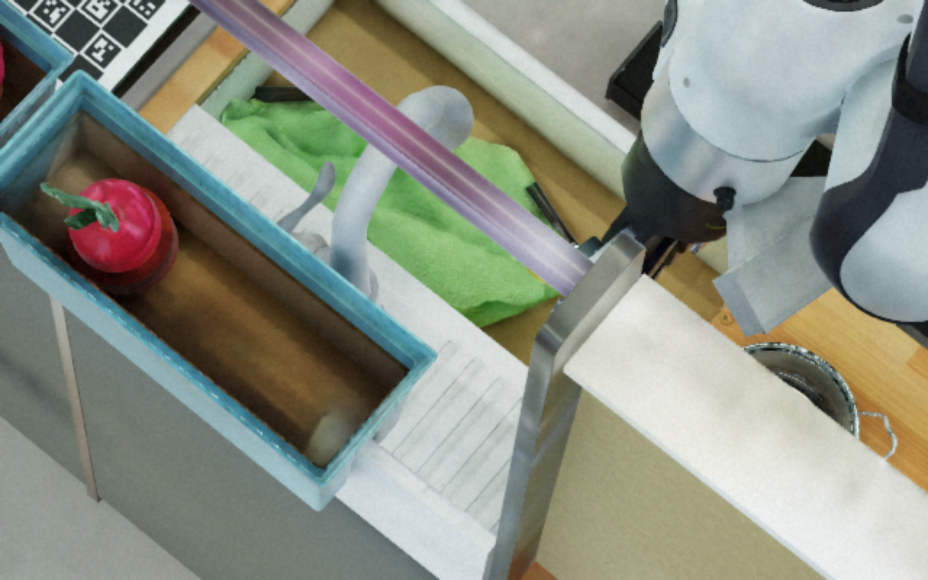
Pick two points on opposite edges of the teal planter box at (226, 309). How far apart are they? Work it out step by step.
Actual size ≈ 26.8 cm
Opposite edges: (13, 137), (384, 437)
Size in the image = sqrt((384 - 13)^2 + (437 - 137)^2) = 477 px
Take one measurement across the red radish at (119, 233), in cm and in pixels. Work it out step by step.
Actual size ≈ 5.2 cm
Opposite edges: (91, 184), (138, 266)
Size in the image = sqrt((138 - 91)^2 + (266 - 184)^2) = 95 px
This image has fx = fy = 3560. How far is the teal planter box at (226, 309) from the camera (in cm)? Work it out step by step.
Depth = focal length * actual size / size in the image = 3560 * 26.8 / 477 = 200.0 cm
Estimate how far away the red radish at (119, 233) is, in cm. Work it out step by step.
Depth = focal length * actual size / size in the image = 3560 * 5.2 / 95 = 194.9 cm
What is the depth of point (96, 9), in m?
2.120
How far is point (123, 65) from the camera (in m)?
2.110
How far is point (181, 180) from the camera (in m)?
1.971
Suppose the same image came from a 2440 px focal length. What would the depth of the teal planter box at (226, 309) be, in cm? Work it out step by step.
Depth = focal length * actual size / size in the image = 2440 * 26.8 / 477 = 137.1 cm
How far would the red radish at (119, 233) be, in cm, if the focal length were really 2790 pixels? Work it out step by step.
Depth = focal length * actual size / size in the image = 2790 * 5.2 / 95 = 152.7 cm
